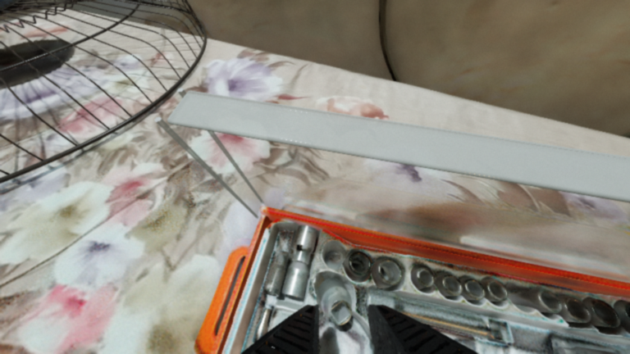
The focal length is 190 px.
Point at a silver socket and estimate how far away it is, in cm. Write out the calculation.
Pixel: (335, 295)
Opposite edges: (320, 306), (350, 296)
Span in the image = sqrt((350 - 320)**2 + (306 - 296)**2) = 32 px
Real span ~ 1.7 cm
Depth = focal length * real span / span in the image = 190 * 1.7 / 32 = 10.1 cm
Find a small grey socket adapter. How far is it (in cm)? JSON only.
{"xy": [277, 267], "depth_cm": 11.3}
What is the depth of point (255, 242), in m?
0.120
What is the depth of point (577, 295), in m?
0.104
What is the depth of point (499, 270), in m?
0.118
